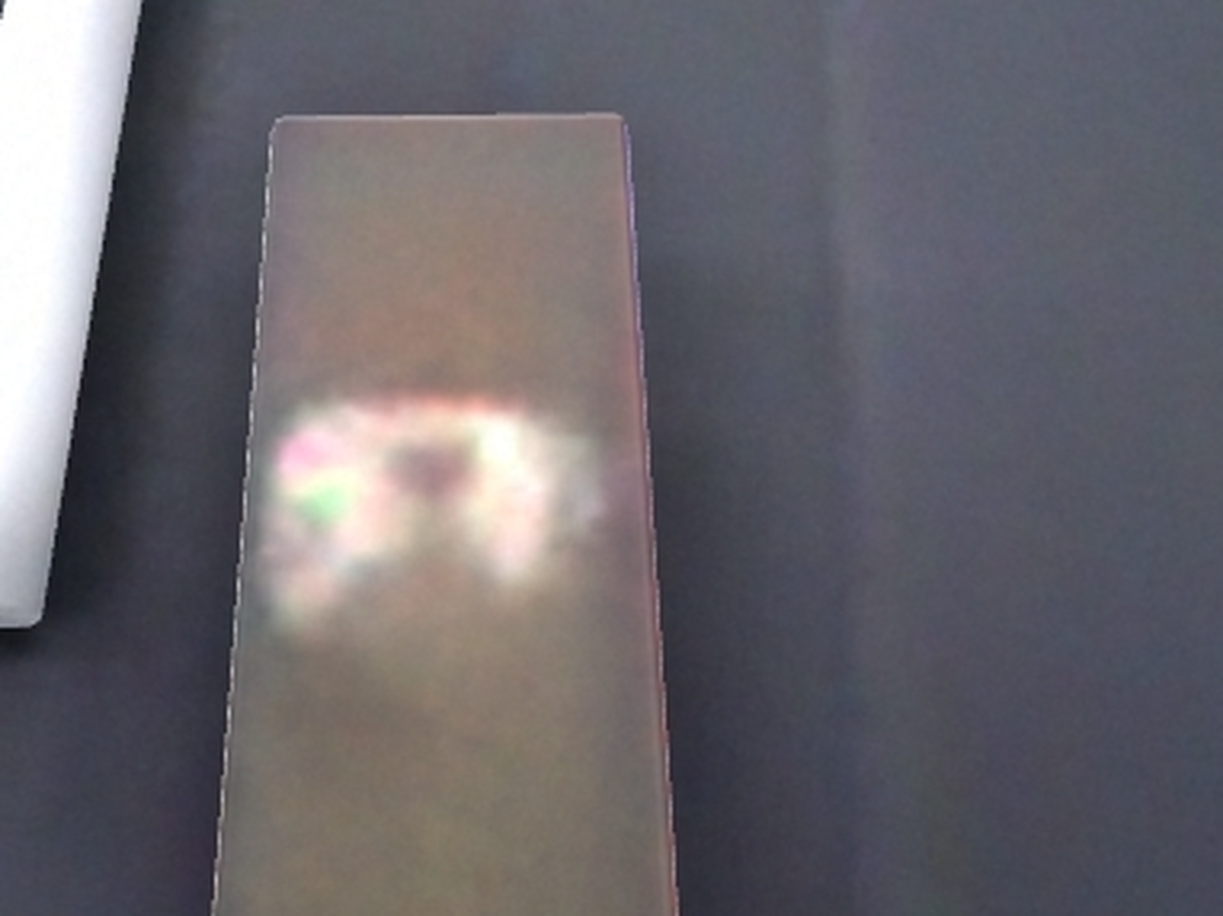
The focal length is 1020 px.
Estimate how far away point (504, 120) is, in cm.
14.6
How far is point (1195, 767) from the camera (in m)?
0.151
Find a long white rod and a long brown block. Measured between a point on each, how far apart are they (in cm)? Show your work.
Long white rod: pixel (49, 152), depth ≈ 16.5 cm
Long brown block: pixel (440, 472), depth ≈ 12.8 cm
Difference in the image plane ≈ 8.0 cm
Depth difference = 16.5 − 12.8 = 3.7 cm
Total distance = √(difference in the image plane² + depth difference²) = √(8.0² + 3.7²) = 8.8 cm
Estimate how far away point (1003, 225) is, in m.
0.181
